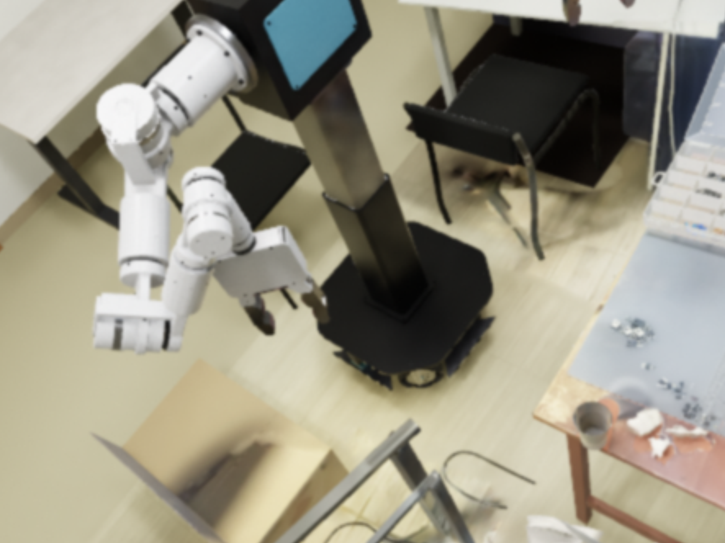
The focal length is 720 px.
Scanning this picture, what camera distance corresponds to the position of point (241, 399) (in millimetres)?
2268

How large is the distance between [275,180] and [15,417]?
4.724 feet

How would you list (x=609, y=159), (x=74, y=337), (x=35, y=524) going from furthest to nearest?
(x=74, y=337) → (x=609, y=159) → (x=35, y=524)

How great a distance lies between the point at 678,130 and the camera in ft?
7.78

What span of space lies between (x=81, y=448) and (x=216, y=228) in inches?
76.67

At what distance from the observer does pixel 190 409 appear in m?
2.29

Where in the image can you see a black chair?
[529, 98]

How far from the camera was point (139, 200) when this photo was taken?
132.1cm

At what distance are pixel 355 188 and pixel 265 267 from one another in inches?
24.32

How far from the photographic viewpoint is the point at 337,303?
7.800ft

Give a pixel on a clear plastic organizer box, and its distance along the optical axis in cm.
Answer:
(679, 185), 169.0 cm

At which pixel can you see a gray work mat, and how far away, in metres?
[683, 301], 1.526 metres

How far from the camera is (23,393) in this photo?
2.85 meters

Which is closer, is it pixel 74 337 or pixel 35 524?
pixel 35 524

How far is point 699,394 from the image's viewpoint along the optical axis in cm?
140.7

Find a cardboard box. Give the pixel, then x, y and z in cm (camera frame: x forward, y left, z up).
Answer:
(233, 498), at (207.4, 38.0, -66.6)

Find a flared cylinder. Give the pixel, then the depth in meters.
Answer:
(596, 424), 1.407 meters

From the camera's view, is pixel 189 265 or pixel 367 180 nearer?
pixel 189 265

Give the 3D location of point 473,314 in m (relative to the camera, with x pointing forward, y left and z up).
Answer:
(2.214, -0.335, -0.133)

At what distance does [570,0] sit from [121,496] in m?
2.06

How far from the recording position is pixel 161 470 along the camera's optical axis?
7.187 feet

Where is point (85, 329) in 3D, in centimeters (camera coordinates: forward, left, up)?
(296.2, 116.7, -24.4)
